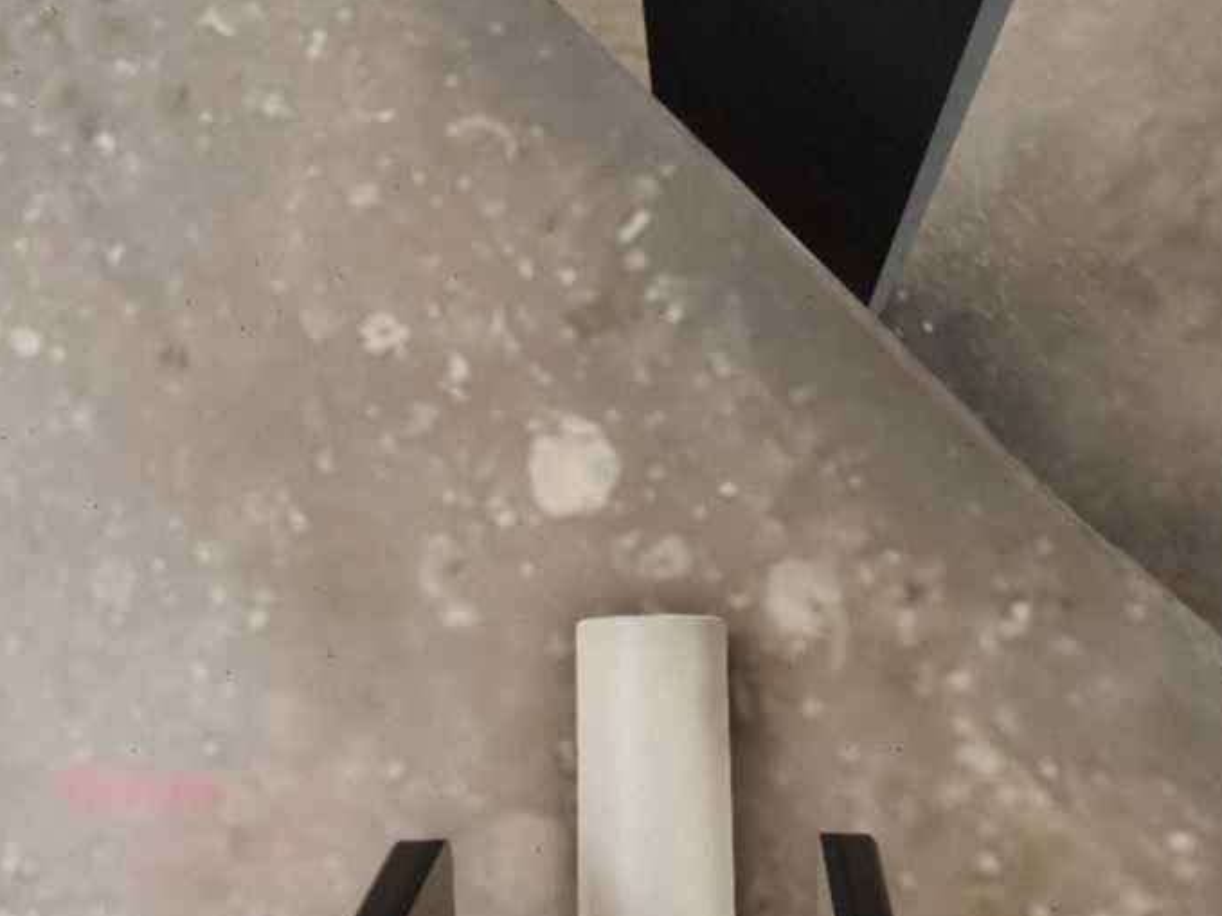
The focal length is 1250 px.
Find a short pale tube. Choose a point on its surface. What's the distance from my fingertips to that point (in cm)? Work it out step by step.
Where the fingertips would meet: pixel (636, 902), depth ≈ 16.1 cm
Short pale tube: pixel (679, 697), depth ≈ 17.4 cm
Ahead = object depth - fingertip depth = 17.4 - 16.1 = 1.3 cm
Right of the fingertips ≈ 0.6 cm
Down from the fingertips ≈ -2.4 cm
Straight-line distance = sqrt(ahead^2 + right^2 + down^2) = sqrt(1.3^2 + 0.6^2 + (-2.4)^2) = 2.8 cm
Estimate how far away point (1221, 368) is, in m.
0.98
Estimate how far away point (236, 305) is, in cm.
21.1
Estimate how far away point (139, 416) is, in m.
0.21
